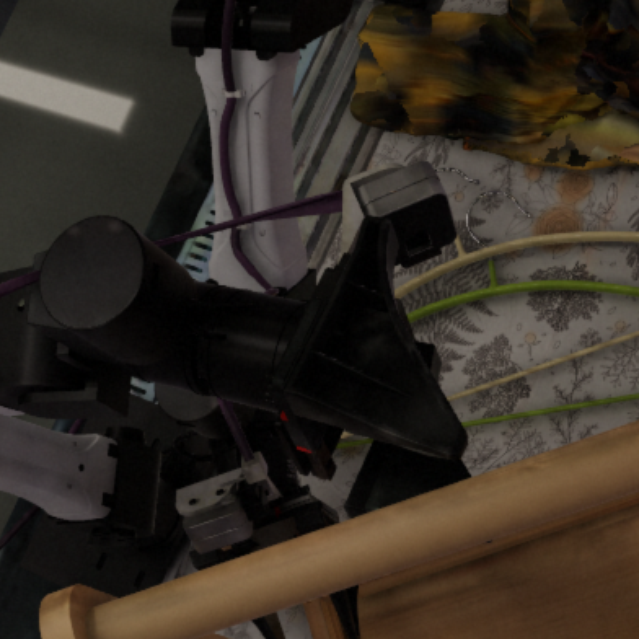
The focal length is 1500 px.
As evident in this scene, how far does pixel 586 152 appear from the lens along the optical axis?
1.269 meters

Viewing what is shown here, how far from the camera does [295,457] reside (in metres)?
0.718

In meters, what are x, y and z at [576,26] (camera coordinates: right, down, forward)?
(0.208, -0.238, 1.250)

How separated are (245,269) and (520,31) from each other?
377 millimetres

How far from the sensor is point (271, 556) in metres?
0.653

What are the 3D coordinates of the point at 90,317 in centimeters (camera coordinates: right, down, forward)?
(-10.5, -0.1, 68.5)

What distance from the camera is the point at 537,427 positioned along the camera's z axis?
1230 millimetres

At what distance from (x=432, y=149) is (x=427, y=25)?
11.7 centimetres

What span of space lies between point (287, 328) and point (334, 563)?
0.426ft

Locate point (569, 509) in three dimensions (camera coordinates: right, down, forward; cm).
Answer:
(10.5, 8.0, 63.2)

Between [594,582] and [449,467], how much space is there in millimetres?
479

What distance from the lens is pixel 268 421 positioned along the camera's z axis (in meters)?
1.099

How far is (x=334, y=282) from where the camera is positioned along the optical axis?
2.362 ft

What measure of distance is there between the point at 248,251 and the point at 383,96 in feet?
1.042

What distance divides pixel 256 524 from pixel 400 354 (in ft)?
1.297

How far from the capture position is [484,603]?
118.9 cm

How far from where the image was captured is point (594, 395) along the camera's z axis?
1.226m

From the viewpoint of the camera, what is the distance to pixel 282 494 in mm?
1059
